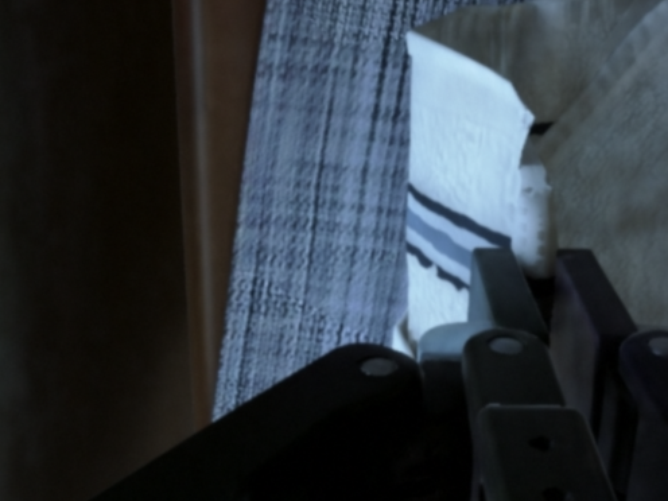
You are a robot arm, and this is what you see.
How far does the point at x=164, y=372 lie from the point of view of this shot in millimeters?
670 millimeters
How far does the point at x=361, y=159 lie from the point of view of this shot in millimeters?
270 millimeters
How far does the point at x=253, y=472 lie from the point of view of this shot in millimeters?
99 millimeters
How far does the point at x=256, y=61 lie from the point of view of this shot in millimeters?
264 millimeters
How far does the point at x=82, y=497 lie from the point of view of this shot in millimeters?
456 millimeters
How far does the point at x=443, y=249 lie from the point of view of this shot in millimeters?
205 millimeters
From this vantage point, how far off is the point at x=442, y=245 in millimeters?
205 millimeters
